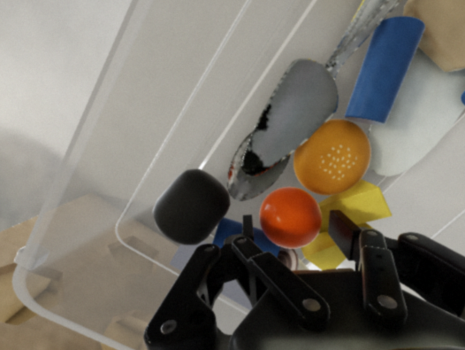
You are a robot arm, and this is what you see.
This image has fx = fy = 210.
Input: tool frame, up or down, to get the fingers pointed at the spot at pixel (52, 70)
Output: up
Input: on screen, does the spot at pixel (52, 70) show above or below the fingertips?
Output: Above
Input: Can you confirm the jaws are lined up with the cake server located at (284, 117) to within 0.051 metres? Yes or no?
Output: No
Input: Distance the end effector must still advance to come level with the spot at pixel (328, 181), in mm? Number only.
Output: 9
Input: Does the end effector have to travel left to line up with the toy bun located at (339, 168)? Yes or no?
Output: No
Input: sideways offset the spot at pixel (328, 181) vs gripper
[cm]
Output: right: 3.1
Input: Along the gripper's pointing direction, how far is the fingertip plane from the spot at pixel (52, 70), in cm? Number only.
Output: 3.5
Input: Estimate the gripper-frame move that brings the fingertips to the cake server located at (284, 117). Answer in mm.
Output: left: 7, up: 79 and forward: 10
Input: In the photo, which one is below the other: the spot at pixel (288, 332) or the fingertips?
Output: The spot at pixel (288, 332)
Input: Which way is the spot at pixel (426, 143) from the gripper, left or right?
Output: right
